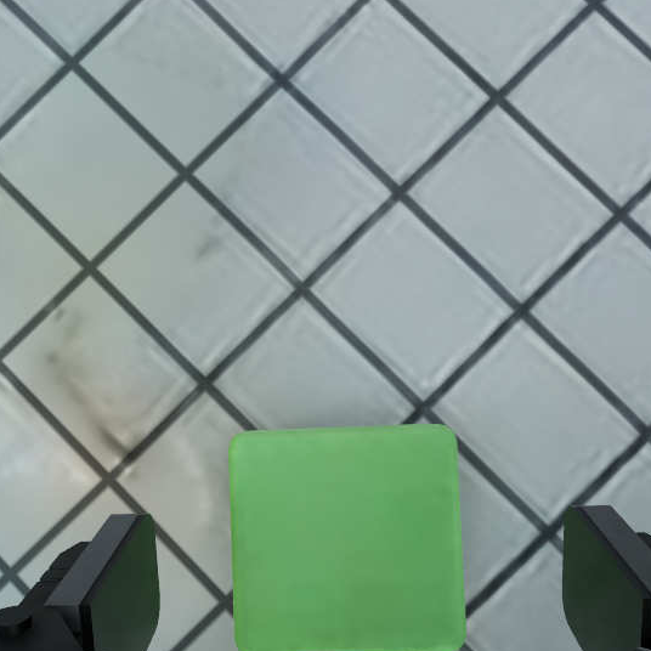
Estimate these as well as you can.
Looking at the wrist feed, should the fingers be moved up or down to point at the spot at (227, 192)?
up
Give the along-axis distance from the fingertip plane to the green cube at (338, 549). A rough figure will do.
1 inch
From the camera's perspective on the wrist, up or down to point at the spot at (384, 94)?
up
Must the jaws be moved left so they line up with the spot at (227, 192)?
yep
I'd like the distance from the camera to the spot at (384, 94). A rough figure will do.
9 inches
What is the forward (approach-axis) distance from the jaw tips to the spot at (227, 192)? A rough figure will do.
4 inches
